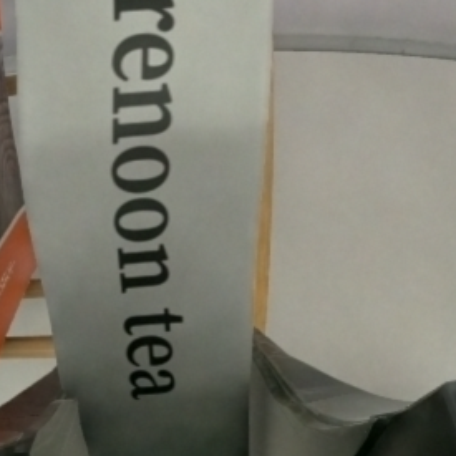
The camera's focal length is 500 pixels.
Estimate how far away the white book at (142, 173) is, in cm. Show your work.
Physical span ≈ 3.8 cm
Edge pixels: (21, 179), (263, 168)
Span in pixels = √((263 - 21)² + (179 - 168)²) = 242 px
Distance = focal length · physical span / span in pixels = 500 · 3.8 / 242 = 7.9 cm
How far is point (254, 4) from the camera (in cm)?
6.2
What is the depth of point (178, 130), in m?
0.07
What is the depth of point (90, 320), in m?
0.09
